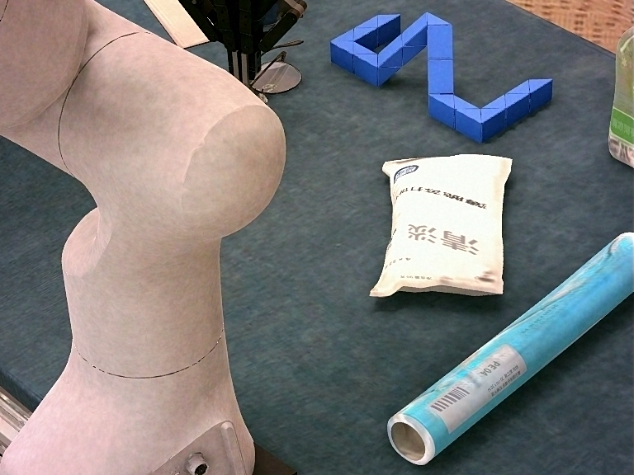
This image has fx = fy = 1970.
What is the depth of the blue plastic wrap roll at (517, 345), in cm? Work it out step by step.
Physical size ≈ 4.3 cm
Edge pixels: (504, 329), (538, 371)
Size in the image = √((538 - 504)² + (371 - 329)²) = 54 px
Distance from the camera = focal length · physical size / size in the image = 1970 · 4.3 / 54 = 156.9 cm
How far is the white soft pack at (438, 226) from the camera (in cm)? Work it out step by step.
Physical size ≈ 9.6 cm
Edge pixels: (392, 223), (501, 230)
Size in the image = √((501 - 392)² + (230 - 223)²) = 109 px
Distance from the camera = focal length · physical size / size in the image = 1970 · 9.6 / 109 = 173.5 cm
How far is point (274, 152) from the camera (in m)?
1.252
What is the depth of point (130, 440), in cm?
140.9
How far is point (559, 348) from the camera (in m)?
1.586
